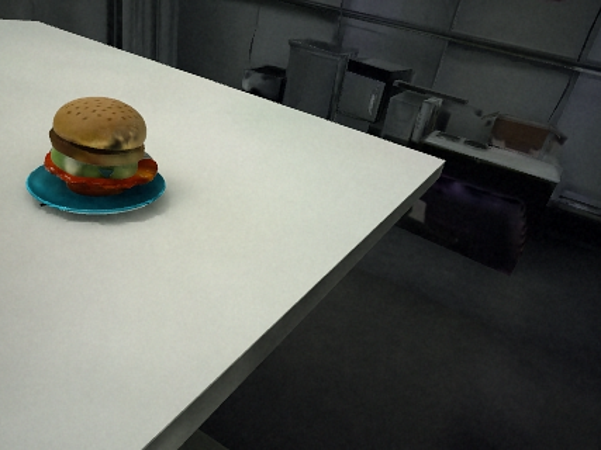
Is the spot at pixel <125, 428> further away from the camera than the toy hamburger at <79, 153>? -> No.
From the camera's point of view, which is nearer: the spot at pixel <61, 432> or the spot at pixel <227, 407>? -> The spot at pixel <61, 432>.
Depth reading at the spot at pixel <144, 345>? -> Roughly 228 mm.
Judge whether the spot at pixel <294, 405> lies more than 600 mm away from the camera. -> Yes.
The toy hamburger at <79, 153> to the spot at pixel <254, 168>, how far? -> Roughly 186 mm.
the camera and the spot at pixel <363, 384> less than 550 mm apart? -> No.
Now find how far the spot at pixel <144, 345> is from the spot at pixel <125, 428>. -> Roughly 48 mm.
How much distance separates the camera from the spot at pixel <254, 168>? -> Roughly 471 mm.
